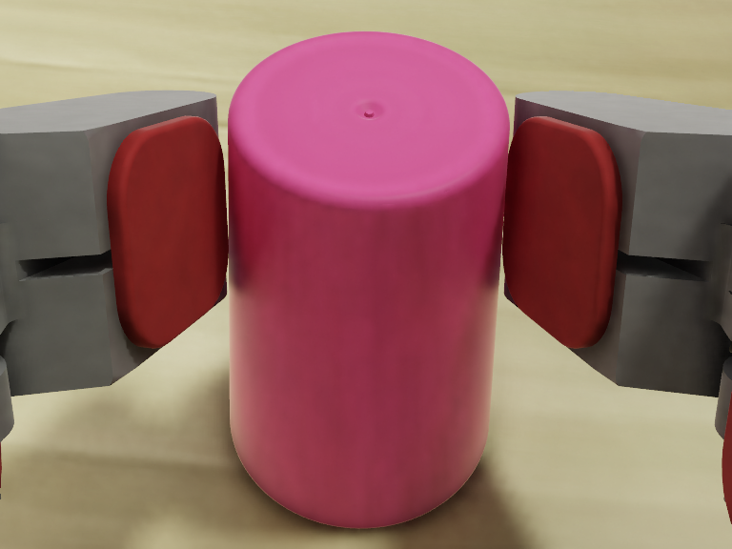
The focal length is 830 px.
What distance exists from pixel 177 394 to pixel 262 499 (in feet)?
0.111

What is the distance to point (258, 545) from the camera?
16.9 cm

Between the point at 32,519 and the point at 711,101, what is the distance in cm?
23.5

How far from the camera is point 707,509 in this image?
0.177m

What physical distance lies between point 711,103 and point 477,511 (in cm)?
16.9

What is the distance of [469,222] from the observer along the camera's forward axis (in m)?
0.123

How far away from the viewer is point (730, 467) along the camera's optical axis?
79 millimetres

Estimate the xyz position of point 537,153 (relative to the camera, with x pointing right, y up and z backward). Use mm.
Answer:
(25, 18, -122)

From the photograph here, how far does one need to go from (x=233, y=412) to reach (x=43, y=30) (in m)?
0.181

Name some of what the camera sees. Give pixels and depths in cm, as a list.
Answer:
- pink cup (334, 380): 13.9 cm

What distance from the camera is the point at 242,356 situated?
0.502 feet

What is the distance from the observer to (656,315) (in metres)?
0.107

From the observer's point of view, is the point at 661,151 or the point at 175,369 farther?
the point at 175,369

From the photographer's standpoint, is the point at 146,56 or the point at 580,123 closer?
the point at 580,123

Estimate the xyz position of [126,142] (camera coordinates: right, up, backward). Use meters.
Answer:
(-0.031, 0.017, -0.107)

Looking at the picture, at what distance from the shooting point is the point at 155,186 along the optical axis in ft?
0.368

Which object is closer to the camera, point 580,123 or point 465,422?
point 580,123

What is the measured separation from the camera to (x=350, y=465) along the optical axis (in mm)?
156
